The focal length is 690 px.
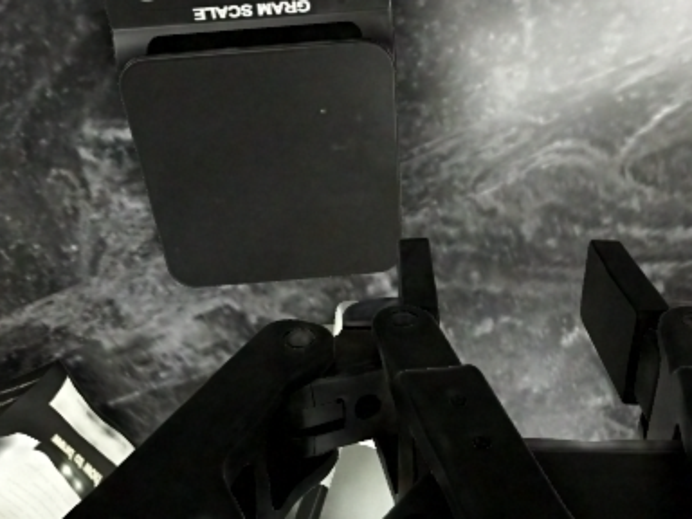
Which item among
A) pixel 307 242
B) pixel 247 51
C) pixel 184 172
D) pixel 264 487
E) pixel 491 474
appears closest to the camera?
pixel 491 474

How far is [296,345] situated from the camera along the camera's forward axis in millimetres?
116

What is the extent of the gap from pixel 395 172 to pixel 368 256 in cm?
5.2

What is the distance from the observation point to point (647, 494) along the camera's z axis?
8.6 cm

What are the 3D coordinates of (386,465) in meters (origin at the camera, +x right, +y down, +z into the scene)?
(0.007, 0.036, 0.120)

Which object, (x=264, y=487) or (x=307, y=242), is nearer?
(x=264, y=487)

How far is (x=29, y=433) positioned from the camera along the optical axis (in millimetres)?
407

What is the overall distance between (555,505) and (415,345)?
4.1 cm

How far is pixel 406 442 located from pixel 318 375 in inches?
0.77

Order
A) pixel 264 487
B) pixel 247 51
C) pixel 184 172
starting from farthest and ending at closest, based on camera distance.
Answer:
1. pixel 184 172
2. pixel 247 51
3. pixel 264 487

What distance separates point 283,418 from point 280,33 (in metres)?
0.245

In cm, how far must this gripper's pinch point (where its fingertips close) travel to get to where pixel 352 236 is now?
20.2

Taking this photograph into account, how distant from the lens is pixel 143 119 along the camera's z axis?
327 mm

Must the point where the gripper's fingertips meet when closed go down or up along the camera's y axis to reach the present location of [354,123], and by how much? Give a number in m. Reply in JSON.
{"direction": "up", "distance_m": 0.068}

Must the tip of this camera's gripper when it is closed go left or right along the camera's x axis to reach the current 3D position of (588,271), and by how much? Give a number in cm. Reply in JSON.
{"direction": "right", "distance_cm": 1.9}

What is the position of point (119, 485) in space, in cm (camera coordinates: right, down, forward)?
(-2.8, 2.8, 8.6)

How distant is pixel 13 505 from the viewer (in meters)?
0.394

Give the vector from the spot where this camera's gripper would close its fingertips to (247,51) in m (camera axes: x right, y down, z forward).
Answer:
(-0.083, -0.097, 0.144)

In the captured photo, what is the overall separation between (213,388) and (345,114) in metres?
0.242

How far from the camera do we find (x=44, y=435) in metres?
0.415

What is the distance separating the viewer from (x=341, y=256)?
14.65 inches

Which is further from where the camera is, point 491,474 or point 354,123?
point 354,123

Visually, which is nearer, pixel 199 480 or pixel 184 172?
pixel 199 480

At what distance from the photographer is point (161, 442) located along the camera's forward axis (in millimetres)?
93

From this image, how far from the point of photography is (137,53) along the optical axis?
320 mm

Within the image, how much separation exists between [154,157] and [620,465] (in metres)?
0.290

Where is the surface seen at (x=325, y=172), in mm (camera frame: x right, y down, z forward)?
(-10, -44, 344)
